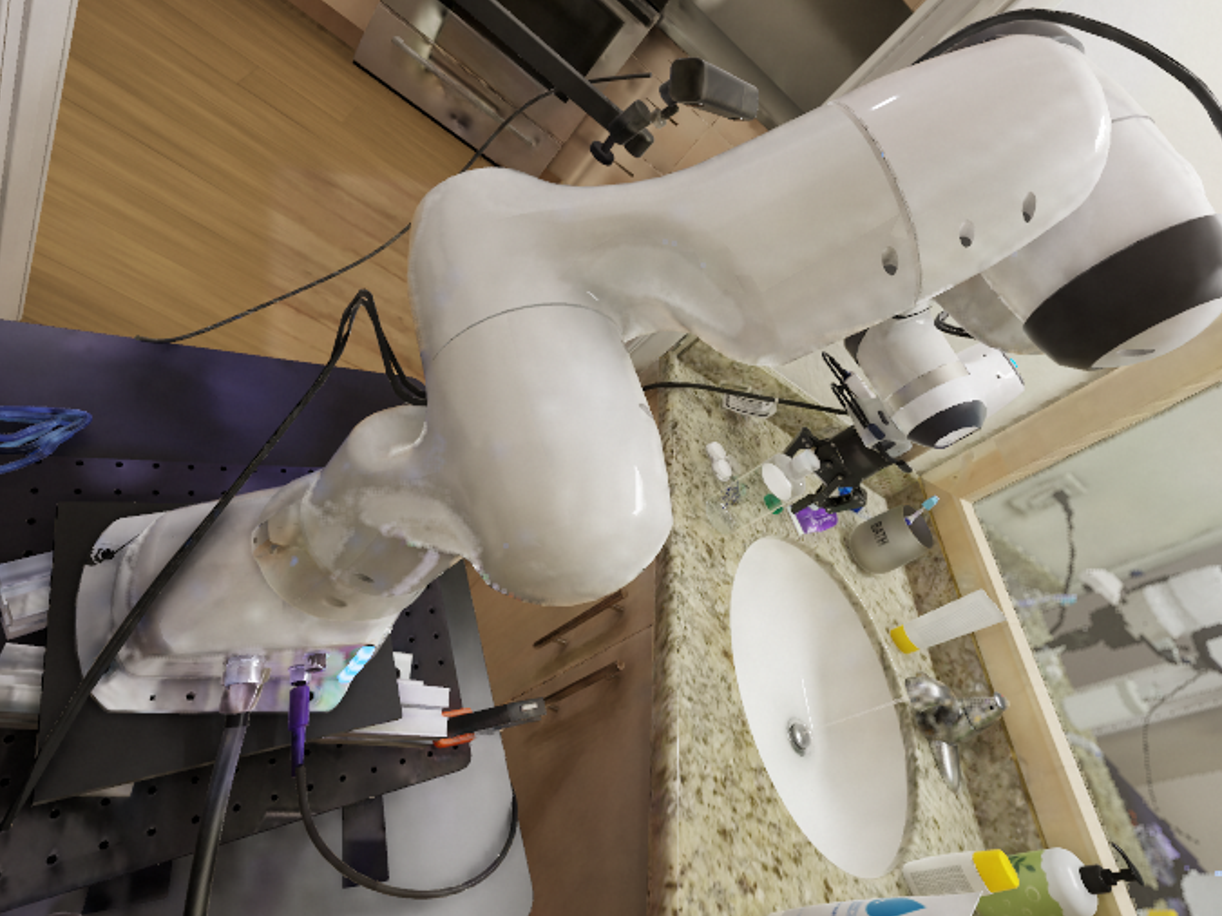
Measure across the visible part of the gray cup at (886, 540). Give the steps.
Real size ≈ 12.7 cm
Edge pixels: (854, 557), (925, 522)
Apparent size = √((925 - 854)² + (557 - 522)²) = 79 px
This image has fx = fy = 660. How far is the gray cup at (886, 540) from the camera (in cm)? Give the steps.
Distance = focal length · real size / apparent size = 660 · 12.7 / 79 = 106.1 cm
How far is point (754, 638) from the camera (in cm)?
101.5
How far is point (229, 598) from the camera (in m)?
0.43
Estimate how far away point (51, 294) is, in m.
1.30
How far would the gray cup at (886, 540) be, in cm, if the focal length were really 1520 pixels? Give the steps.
Distance = focal length · real size / apparent size = 1520 · 12.7 / 79 = 244.4 cm
